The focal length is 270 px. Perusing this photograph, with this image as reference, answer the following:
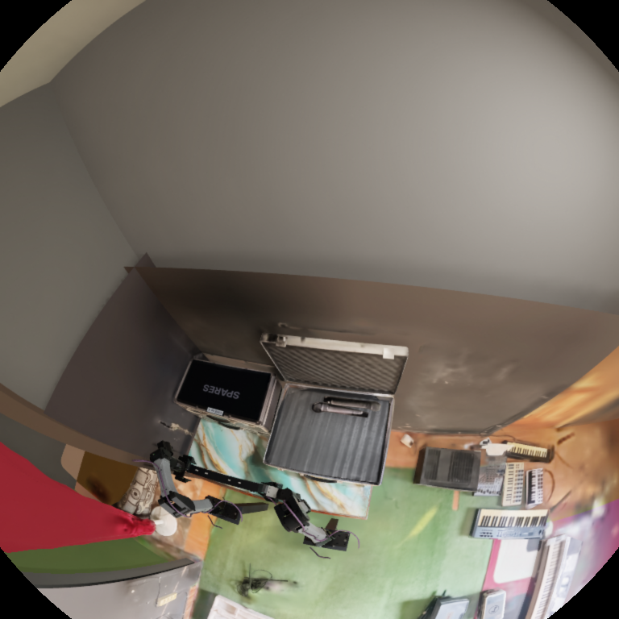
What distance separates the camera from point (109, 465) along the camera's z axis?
1566 mm

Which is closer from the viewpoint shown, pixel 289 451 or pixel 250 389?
pixel 289 451

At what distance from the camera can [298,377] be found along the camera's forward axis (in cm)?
124.3

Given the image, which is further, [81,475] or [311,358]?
[81,475]

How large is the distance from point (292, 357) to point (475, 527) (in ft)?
6.397

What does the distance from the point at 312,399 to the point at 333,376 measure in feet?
0.675

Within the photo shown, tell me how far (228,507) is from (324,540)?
1.747ft

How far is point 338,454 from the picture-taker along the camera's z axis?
1071 mm

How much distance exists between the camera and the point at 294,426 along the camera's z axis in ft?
3.869

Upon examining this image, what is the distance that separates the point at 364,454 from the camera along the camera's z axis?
1052 millimetres

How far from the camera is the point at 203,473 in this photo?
105.4cm

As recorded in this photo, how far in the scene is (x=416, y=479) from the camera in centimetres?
158.4

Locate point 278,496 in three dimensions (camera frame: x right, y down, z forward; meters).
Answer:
(-0.143, 0.863, 1.026)

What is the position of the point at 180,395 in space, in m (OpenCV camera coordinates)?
(-0.668, 0.443, 1.231)

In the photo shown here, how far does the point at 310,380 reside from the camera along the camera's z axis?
1236 mm

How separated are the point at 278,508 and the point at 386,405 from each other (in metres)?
0.674

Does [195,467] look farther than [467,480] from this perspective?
No
